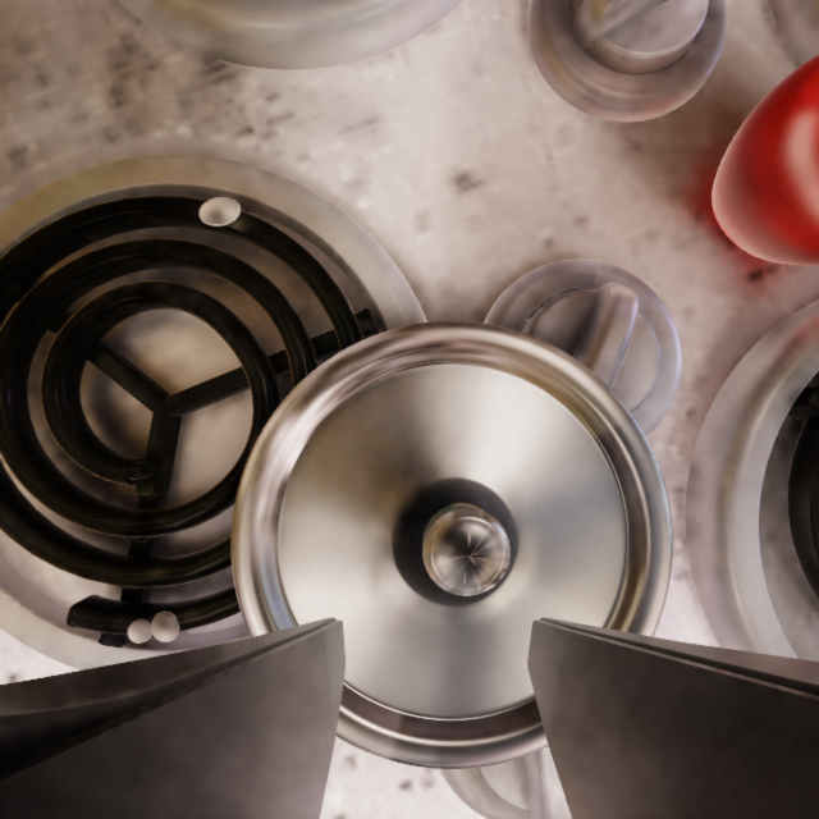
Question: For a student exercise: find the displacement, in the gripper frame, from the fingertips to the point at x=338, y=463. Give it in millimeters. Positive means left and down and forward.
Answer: [21, -21, 29]

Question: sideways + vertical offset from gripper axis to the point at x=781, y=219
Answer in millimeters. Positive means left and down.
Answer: [-76, -72]

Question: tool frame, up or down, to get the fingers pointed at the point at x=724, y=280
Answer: up

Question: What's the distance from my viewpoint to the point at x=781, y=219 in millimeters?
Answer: 102

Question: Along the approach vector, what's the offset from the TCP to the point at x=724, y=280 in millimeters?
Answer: 69

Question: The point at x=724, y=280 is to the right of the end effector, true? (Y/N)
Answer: Y

